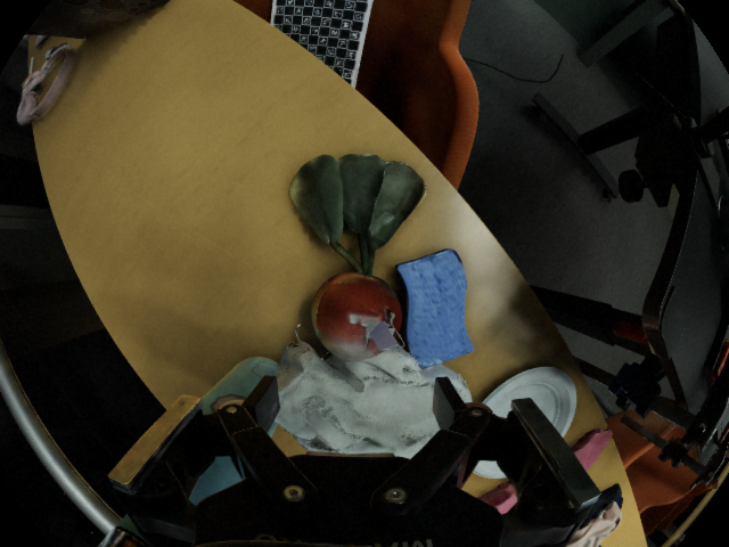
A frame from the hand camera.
the spot at column 181, row 15 depth: 9.8 inches
farthest of the spot at column 412, row 59 and the spot at column 260, row 31: The spot at column 412, row 59
the spot at column 515, row 325 depth: 11.3 inches
range to the spot at column 370, row 30: 16.2 inches
the spot at column 375, row 129 range from camera: 10.7 inches
the spot at column 370, row 30 ↔ the spot at column 260, row 31 distance: 10.4 inches
